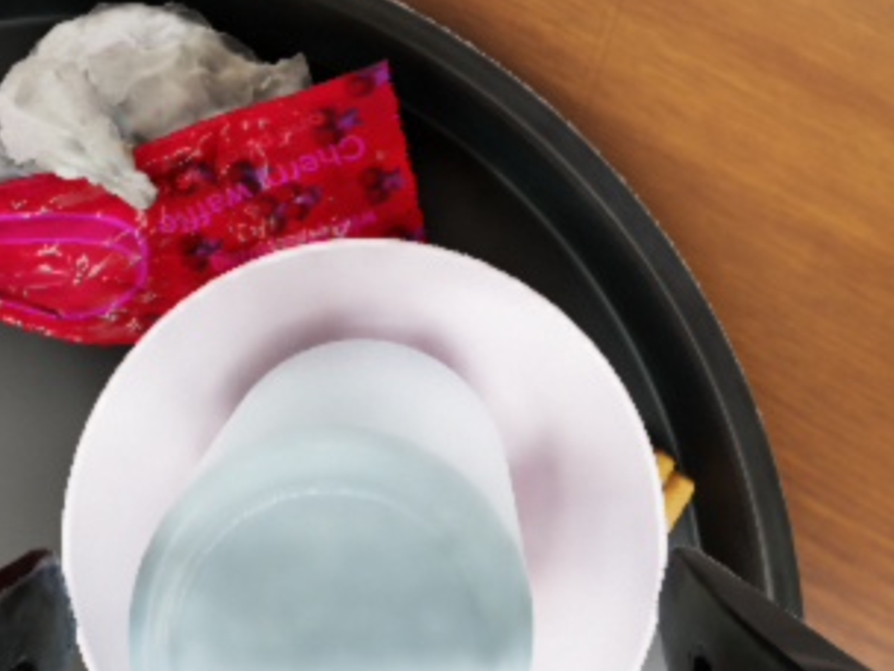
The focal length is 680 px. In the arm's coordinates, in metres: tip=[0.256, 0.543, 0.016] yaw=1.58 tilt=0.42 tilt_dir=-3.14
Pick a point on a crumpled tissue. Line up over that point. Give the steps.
Crumpled tissue: at (139, 54)
Spot straight below the gripper: (381, 461)
Gap right in the picture ≈ -0.057 m
Gap up in the picture ≈ 0.102 m
Picture right, in the arm's axes = (cos(yaw), sin(yaw)) = (cos(1.58), sin(1.58)) = (-0.009, 1.000)
Picture up, in the arm's axes = (-sin(yaw), cos(yaw)) = (-1.000, -0.009)
Move = gap right × picture right + gap up × picture up = -0.057 × (-0.009, 1.000) + 0.102 × (-1.000, -0.009) = (-0.101, -0.058) m
New position = tip + move = (0.256, 0.543) + (-0.101, -0.058) = (0.155, 0.485) m
Length of the move = √((-0.101)² + (-0.058)²) = 0.116 m
Already lined up (within 0.02 m)? 0.116 ≥ 0.02, so no
